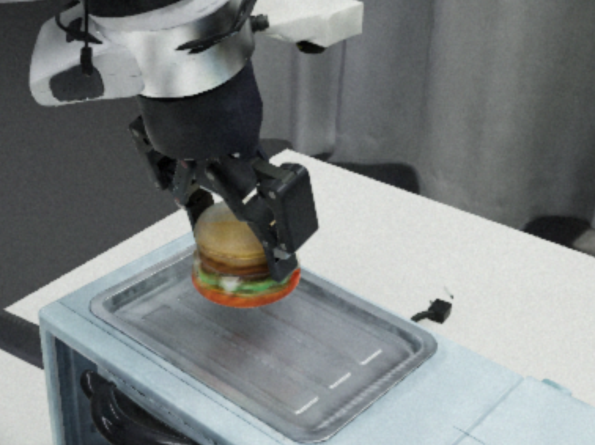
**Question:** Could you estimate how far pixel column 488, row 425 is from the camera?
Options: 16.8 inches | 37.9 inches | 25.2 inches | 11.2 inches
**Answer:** 25.2 inches

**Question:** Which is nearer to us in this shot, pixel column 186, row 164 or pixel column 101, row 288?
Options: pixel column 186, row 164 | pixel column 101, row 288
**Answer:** pixel column 186, row 164

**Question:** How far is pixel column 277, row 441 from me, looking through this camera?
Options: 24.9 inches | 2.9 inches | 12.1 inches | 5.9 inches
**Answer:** 24.9 inches

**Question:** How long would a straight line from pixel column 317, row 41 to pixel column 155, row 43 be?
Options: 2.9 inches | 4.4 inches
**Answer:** 4.4 inches

